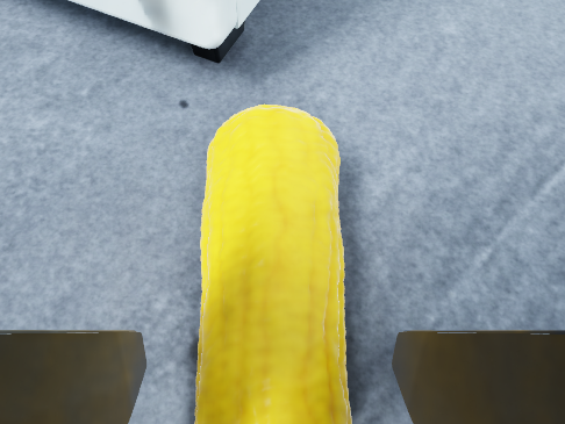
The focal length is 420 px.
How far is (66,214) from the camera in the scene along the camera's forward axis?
0.149 meters

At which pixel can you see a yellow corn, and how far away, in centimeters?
(266, 214), 10.7 centimeters

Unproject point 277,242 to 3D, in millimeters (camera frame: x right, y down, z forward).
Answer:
(-1, 7, 103)

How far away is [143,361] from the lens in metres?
0.105

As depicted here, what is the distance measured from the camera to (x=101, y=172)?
15.8cm

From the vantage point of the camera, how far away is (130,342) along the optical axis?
9.4 cm

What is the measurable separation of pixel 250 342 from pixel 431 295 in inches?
2.88

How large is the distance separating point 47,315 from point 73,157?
0.062m

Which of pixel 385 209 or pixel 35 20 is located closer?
pixel 385 209

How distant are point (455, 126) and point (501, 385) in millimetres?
132

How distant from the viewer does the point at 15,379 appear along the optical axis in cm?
5.2

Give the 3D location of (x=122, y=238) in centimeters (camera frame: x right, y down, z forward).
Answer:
(-5.6, 0.9, 14.5)

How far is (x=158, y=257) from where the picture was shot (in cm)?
14.2

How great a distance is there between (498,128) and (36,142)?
18.4 centimetres

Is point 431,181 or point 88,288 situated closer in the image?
point 88,288

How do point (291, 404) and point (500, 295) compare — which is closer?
point (291, 404)

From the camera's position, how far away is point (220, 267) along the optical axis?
10.6 cm

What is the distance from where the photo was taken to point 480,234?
15.2 cm
